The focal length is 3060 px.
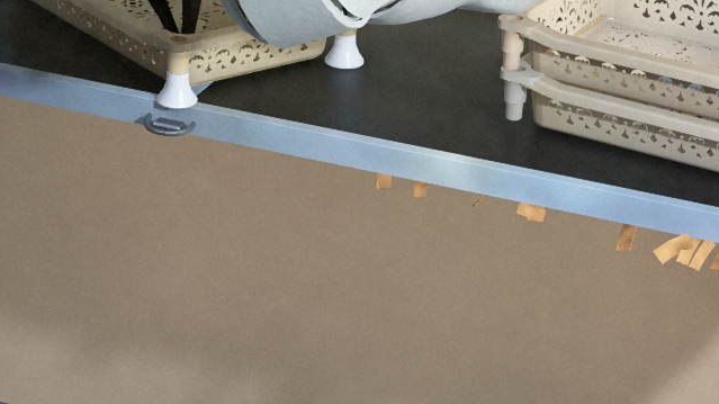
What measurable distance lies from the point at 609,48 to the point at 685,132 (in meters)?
0.091

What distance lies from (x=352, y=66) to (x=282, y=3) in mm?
679

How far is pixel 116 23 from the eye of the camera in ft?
8.442

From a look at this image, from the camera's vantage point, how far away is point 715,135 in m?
2.423

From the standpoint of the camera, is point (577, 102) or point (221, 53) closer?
point (577, 102)

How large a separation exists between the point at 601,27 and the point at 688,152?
0.202 m

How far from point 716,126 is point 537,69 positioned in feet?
0.546

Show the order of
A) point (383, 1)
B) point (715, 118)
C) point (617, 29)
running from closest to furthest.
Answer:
point (383, 1) < point (715, 118) < point (617, 29)

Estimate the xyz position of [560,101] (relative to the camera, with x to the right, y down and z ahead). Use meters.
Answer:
(0.164, -0.081, 2.482)

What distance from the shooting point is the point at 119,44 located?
261.2cm

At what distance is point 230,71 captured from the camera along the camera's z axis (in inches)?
101.57

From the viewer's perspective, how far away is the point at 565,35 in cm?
247.3

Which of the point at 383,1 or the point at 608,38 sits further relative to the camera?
the point at 608,38

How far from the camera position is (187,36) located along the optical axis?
2527 millimetres

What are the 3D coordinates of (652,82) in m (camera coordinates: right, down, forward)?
(0.240, -0.098, 2.512)

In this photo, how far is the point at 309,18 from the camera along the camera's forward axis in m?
1.957

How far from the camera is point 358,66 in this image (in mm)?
2631

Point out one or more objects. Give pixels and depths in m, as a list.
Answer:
- stacked beige baskets (630,68): 2.460 m
- white flared cone (183,96): 2.530 m
